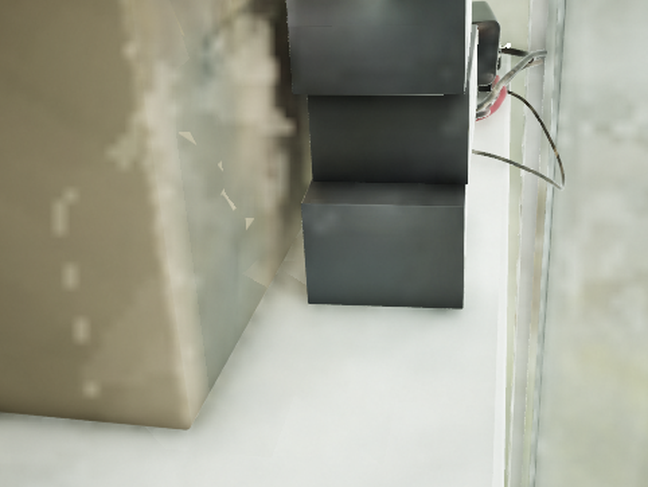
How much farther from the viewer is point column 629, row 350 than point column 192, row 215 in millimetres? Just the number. 509
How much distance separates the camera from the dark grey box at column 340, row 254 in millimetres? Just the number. 422
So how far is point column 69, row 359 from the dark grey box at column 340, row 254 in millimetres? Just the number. 134
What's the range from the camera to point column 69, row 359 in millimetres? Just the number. 349
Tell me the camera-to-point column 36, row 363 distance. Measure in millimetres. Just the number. 353
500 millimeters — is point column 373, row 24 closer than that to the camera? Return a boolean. true
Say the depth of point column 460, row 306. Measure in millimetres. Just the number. 424
